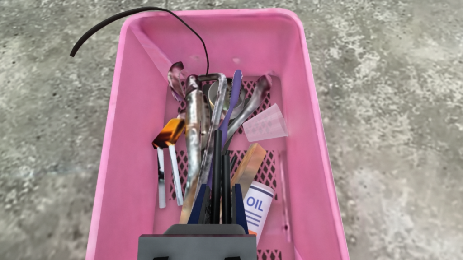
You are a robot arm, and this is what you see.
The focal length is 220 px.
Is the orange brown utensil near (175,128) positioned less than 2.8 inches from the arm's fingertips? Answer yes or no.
No.
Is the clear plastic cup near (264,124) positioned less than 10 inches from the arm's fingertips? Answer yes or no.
Yes.
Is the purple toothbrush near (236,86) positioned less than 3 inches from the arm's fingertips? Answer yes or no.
No.
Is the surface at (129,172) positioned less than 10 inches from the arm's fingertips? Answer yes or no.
Yes.
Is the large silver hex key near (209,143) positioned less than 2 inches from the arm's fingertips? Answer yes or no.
No.
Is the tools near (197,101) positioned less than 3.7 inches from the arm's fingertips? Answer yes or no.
No.
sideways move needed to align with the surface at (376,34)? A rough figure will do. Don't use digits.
Right eleven inches.
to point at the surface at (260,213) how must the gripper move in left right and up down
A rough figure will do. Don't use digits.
Right two inches / down three inches.
